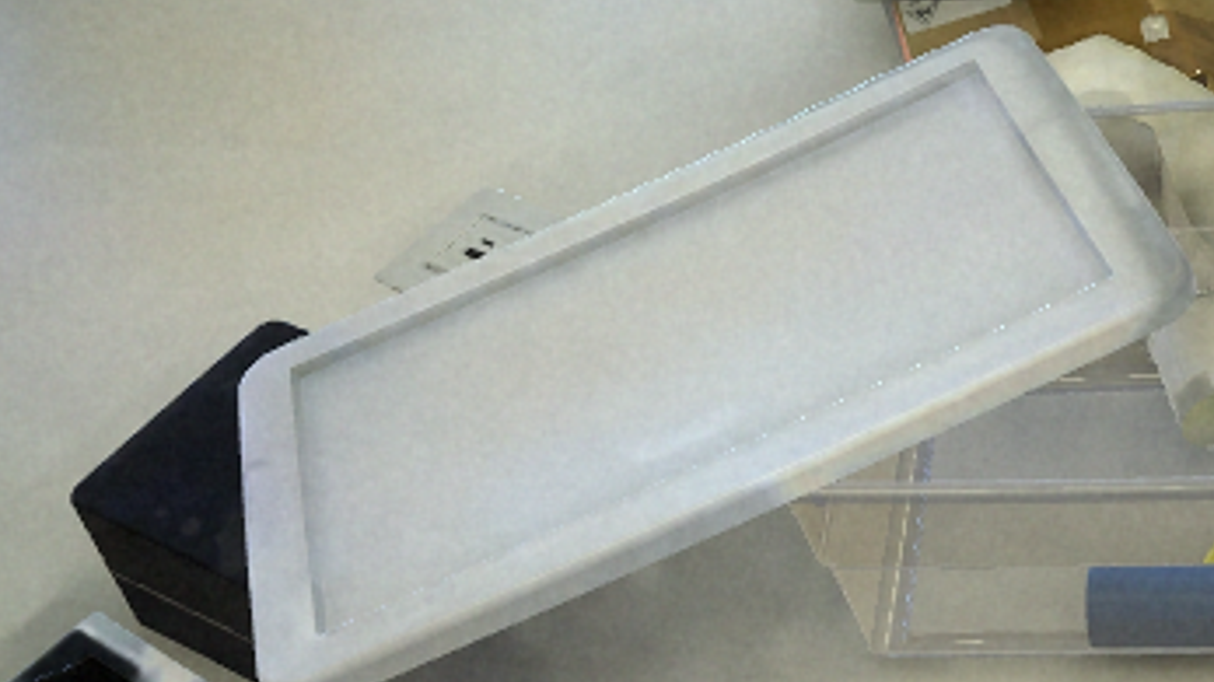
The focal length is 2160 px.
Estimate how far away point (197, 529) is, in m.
0.799
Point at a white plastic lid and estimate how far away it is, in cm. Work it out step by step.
Pixel: (407, 435)
Edge pixels: (248, 554), (1119, 159)
Span in pixels = sqrt((1119 - 248)^2 + (554 - 159)^2) = 956 px
True span: about 33.2 cm
Depth = focal length * true span / span in pixels = 2160 * 33.2 / 956 = 75.0 cm
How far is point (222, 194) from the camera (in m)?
1.088
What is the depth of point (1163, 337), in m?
0.836
